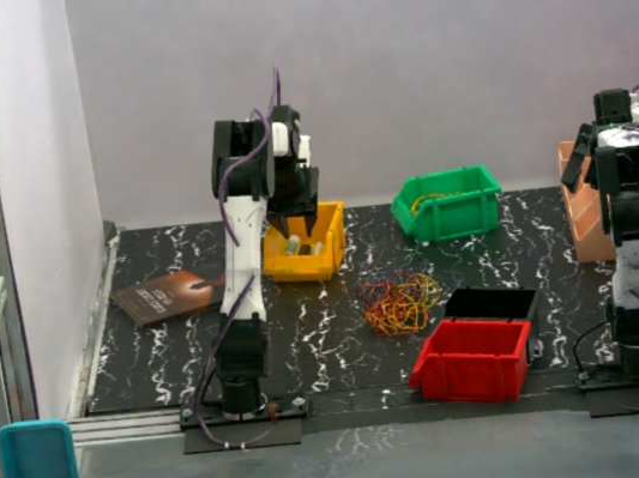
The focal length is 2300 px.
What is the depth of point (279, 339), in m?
3.815
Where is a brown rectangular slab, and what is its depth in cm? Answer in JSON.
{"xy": [167, 292], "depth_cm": 400.3}
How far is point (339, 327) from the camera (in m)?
3.829
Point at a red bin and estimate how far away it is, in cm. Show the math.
Pixel: (450, 375)
Edge pixels: (418, 359), (527, 363)
Span in pixels = √((527 - 418)² + (363 - 359)²) = 109 px
Physical span ≈ 17.1 cm
Distance from the camera = focal length · physical span / span in pixels = 2300 · 17.1 / 109 = 360.8 cm
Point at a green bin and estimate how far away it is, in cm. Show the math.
Pixel: (452, 224)
Edge pixels: (394, 215), (496, 196)
Span in pixels = √((496 - 394)² + (215 - 196)²) = 104 px
Physical span ≈ 18.9 cm
Distance from the camera = focal length · physical span / span in pixels = 2300 · 18.9 / 104 = 418.0 cm
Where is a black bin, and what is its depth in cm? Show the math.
Pixel: (457, 304)
Edge pixels: (446, 301), (539, 326)
Span in pixels = √((539 - 446)² + (326 - 301)²) = 96 px
Physical span ≈ 15.9 cm
Distance from the camera = focal length · physical span / span in pixels = 2300 · 15.9 / 96 = 380.9 cm
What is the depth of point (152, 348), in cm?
384.0
